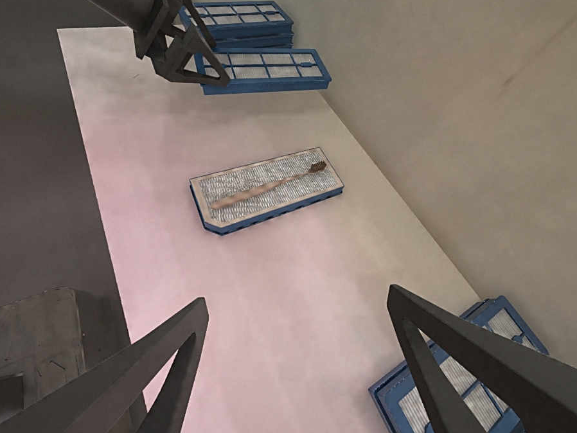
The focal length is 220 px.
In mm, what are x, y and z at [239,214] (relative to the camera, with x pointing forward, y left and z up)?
(285, 60, 5)

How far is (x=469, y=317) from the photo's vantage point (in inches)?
10.46

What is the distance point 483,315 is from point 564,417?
0.289 metres

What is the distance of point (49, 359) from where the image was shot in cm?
62.9

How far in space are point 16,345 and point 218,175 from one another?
0.804 meters

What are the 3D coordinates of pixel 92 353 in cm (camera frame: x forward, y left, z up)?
(67.9, 55.8, -39.0)

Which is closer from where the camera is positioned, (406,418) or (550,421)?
(550,421)

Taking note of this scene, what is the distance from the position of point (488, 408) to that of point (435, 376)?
0.237 meters

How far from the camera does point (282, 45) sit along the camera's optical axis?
1.537ft

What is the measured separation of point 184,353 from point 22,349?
35.15 inches

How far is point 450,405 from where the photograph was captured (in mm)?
76

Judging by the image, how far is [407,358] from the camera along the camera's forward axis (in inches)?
3.61

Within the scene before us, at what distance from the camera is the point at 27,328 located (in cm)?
65.0

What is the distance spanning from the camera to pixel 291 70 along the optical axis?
36.1 centimetres

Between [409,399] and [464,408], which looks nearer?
[464,408]

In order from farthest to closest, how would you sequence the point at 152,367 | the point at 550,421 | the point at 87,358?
the point at 87,358 > the point at 152,367 > the point at 550,421

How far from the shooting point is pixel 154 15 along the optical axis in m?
0.234

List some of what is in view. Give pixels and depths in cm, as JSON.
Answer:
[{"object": "blue filter", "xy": [390, 377], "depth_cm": 23.0}, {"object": "long wooden brush", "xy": [232, 200], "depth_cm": 28.1}]
